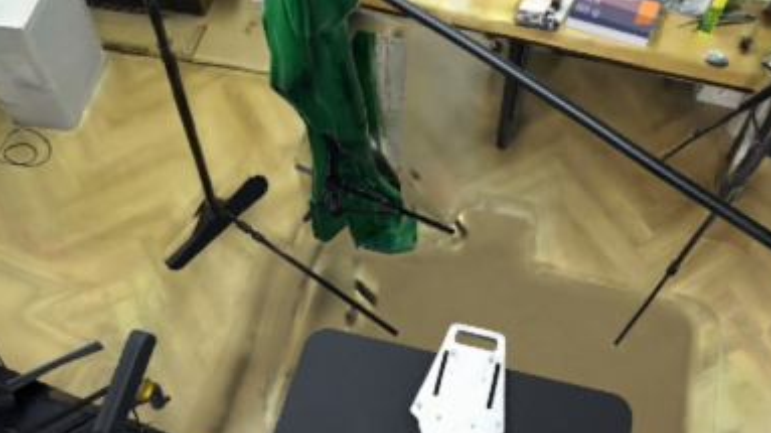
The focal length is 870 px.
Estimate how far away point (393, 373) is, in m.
1.762
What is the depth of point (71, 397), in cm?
160.3
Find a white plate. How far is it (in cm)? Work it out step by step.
Pixel: (464, 383)
Endpoints: (418, 392), (502, 395)
Span in pixels = √((502 - 418)² + (395 - 392)²) = 84 px
Real span ≈ 16.8 cm
Distance from the camera = focal length × real span / span in pixels = 870 × 16.8 / 84 = 174.0 cm
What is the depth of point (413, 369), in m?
1.770
